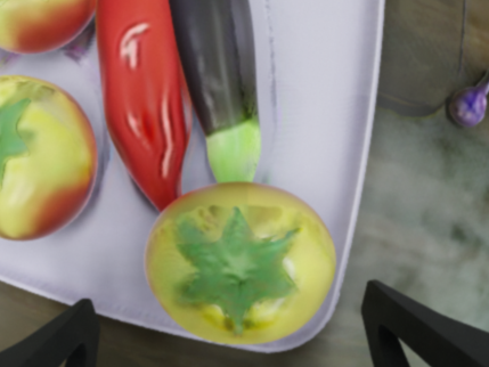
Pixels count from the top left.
fingertips to pixel 136,280, forward component along the approach axis only?
a. 5 cm
b. 3 cm
a. 5 cm
My fingers vs pixel 306,59: how far apart, left to right?
a. left 4 cm
b. right 4 cm
b. right 4 cm
What does the arm have to do, in the gripper's frame, to bring its fingertips to the yellow red tomato at 282,252? Round it.
right 2 cm, up 1 cm and forward 1 cm
If I'm looking through this camera, how far away is the dark purple eggplant?
a. 73 cm
b. 14 cm
c. 25 cm
d. 42 cm
b. 14 cm
What is the Euclidean distance from the gripper fingertips to the red chili pepper at 160,127?
a. 8 cm
b. 11 cm
a. 8 cm
Sideways distance, fingertips to pixel 136,280?
a. right 4 cm
b. left 4 cm
b. left 4 cm
Is the pointing axis of your fingers within 4 cm of the dark purple eggplant?
a. No
b. Yes
a. No
how far ahead of the gripper tips is pixel 306,59 along its axis
a. 19 cm
b. 10 cm
b. 10 cm
